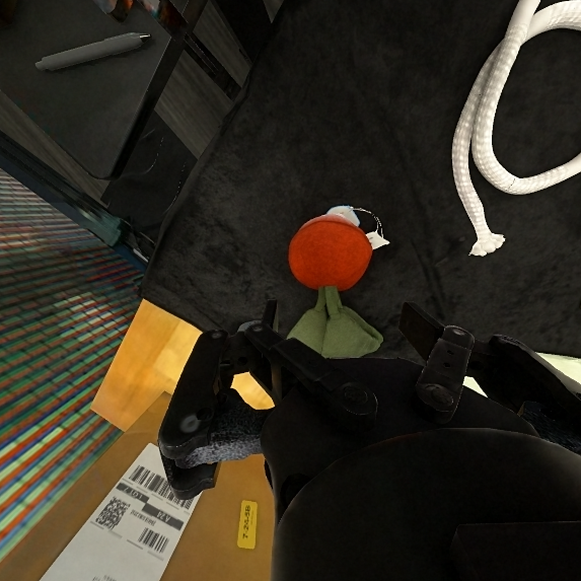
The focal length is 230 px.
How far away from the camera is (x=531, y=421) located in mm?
71

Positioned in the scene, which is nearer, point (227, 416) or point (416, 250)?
point (227, 416)

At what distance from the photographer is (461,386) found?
0.07 m

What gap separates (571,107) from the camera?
7.76 inches

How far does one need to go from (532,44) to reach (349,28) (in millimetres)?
152

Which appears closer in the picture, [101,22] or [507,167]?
[507,167]

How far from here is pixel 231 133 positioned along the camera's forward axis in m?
0.26

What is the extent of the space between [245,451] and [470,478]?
0.06m

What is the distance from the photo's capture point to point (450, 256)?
24.7cm

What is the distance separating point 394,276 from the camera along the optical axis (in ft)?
0.89

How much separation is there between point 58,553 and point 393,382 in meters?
0.38

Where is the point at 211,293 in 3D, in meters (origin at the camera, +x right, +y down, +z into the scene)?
(-0.113, 0.005, 0.324)

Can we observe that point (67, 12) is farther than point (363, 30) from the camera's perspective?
Yes

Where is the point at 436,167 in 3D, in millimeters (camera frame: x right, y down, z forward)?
(144, -121, 225)

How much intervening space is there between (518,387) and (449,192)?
0.20 m

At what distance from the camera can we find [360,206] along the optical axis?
25.3 centimetres

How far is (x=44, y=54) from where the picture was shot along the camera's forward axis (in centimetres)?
26.1

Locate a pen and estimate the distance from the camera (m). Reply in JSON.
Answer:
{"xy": [121, 46], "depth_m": 0.234}
